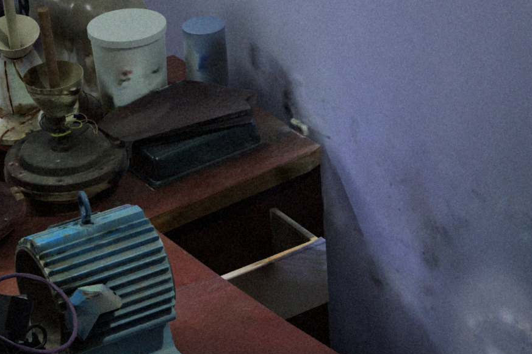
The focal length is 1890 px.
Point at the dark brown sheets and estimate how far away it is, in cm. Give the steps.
Position in the image: (189, 105)
Endpoints: (97, 123), (257, 93)
Size in the image = √((257 − 97)² + (123 − 93)²) = 163 px
Real size ≈ 30.7 cm
Depth = focal length × real size / size in the image = 1890 × 30.7 / 163 = 356.0 cm
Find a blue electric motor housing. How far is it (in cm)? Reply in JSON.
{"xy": [113, 327], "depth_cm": 284.1}
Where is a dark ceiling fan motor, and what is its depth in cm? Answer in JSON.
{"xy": [46, 170], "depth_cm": 331.2}
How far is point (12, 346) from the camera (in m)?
2.63
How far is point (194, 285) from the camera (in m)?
3.11
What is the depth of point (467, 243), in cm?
320.3
